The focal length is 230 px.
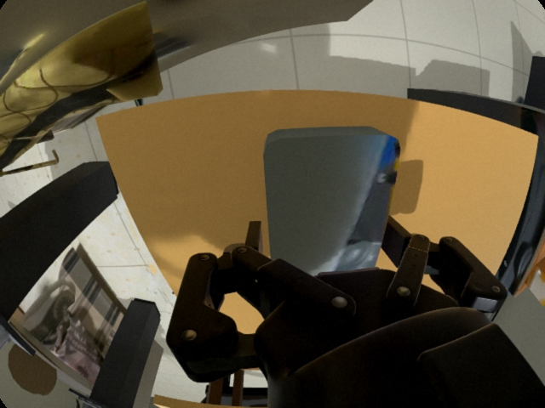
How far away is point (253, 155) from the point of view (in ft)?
0.48

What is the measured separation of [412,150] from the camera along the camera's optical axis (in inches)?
5.59

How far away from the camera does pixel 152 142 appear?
13.9cm

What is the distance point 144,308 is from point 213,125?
3.090ft

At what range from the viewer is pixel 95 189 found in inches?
18.52

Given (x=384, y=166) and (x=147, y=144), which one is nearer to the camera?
(x=384, y=166)

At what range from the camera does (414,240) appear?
110 millimetres

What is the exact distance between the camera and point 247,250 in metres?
0.11

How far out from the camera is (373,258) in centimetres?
15.1

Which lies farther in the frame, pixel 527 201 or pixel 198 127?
pixel 527 201

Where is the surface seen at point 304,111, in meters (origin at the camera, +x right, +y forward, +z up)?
(0.019, 0.132, 0.056)

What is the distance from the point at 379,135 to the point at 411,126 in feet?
0.16

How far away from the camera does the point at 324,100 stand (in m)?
0.13

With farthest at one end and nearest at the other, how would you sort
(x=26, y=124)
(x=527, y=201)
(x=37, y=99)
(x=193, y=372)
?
(x=527, y=201), (x=26, y=124), (x=37, y=99), (x=193, y=372)

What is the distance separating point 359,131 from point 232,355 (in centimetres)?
12.4

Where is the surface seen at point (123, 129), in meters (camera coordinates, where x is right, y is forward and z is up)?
(-0.105, 0.134, 0.053)

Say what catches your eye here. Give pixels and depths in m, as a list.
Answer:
- yellow patterned fabric (62, 74): 0.096 m

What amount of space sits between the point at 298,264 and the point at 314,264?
11 mm
